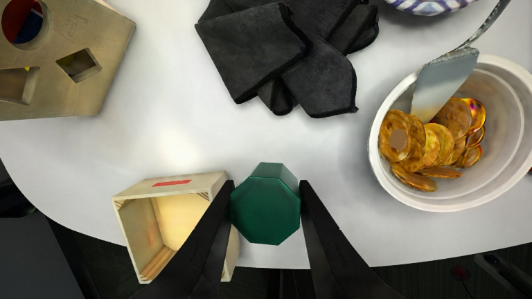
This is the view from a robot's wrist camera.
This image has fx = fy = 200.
the green block at (264, 220) width, estimated (cm):
4.8
